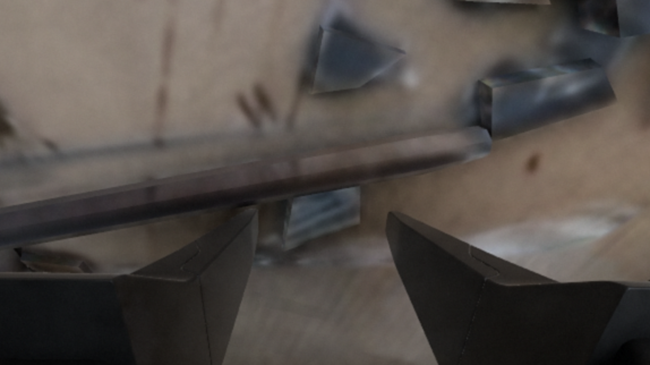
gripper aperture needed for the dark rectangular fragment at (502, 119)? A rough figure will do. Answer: 2 cm
